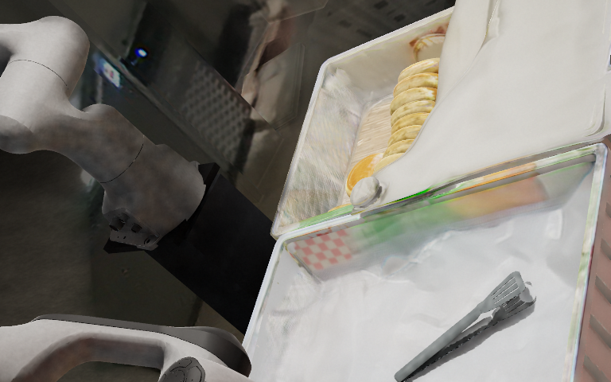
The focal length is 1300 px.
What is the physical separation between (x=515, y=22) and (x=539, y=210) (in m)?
0.345

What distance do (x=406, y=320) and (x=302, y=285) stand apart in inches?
8.75

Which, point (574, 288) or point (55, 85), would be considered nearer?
point (574, 288)

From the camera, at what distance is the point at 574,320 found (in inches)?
60.93

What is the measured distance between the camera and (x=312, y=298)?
2.057m

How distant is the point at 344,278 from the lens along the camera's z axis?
6.697 ft

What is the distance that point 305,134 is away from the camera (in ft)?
7.260

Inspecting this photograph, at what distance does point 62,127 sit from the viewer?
2.053m

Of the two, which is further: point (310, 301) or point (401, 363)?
point (310, 301)

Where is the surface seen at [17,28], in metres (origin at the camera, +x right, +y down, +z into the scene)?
(-0.460, -0.260, 2.070)

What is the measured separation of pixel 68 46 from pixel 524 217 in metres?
0.785

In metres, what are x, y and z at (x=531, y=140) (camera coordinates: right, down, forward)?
(0.313, -0.070, 1.802)

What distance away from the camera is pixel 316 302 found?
2056 mm

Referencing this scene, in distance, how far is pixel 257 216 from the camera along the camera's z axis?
229.9 centimetres

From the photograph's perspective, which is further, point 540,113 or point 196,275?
point 196,275

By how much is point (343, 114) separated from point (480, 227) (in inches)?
20.31

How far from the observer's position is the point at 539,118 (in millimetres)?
1830
